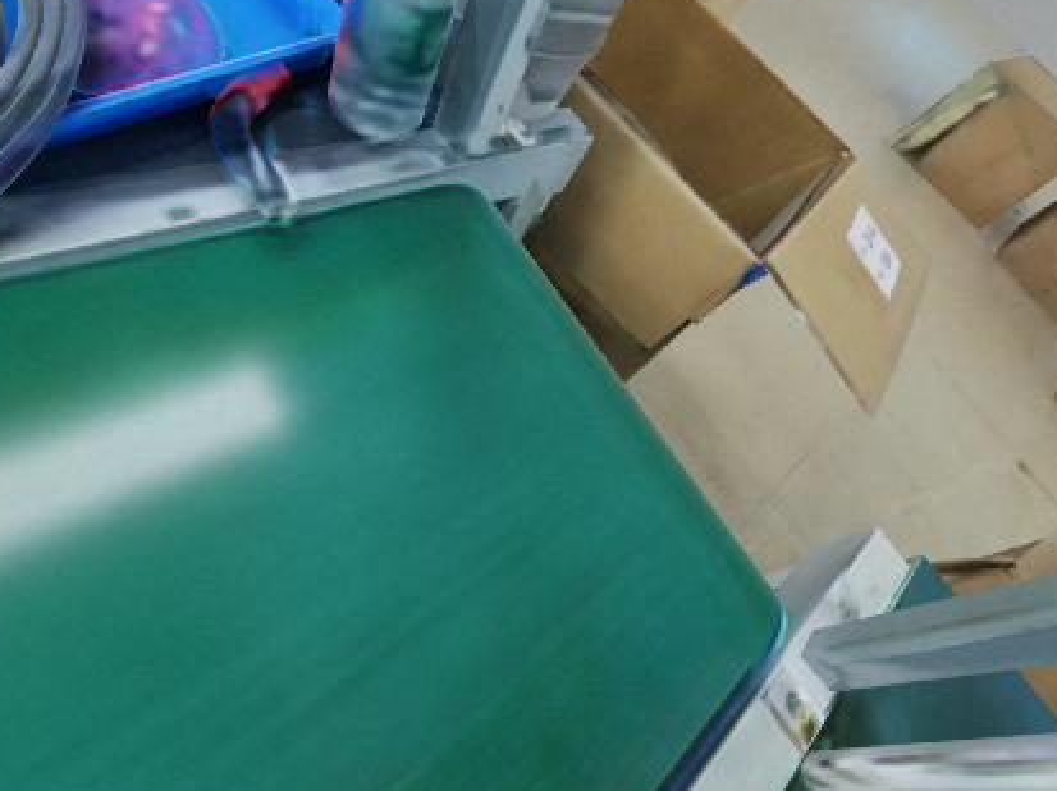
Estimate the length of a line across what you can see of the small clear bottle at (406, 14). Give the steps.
Physical size ~ 6.6 cm
Edges: (343, 4), (452, 22)
Size in pixels = sqrt((452 - 343)**2 + (22 - 4)**2) = 110 px
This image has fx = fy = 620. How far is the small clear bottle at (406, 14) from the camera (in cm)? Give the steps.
Depth = focal length * physical size / size in pixels = 620 * 6.6 / 110 = 37.2 cm
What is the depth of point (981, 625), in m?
0.30
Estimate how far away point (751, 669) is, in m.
0.38
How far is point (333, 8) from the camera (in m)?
0.45
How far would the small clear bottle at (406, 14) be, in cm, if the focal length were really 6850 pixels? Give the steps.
Depth = focal length * physical size / size in pixels = 6850 * 6.6 / 110 = 411.0 cm
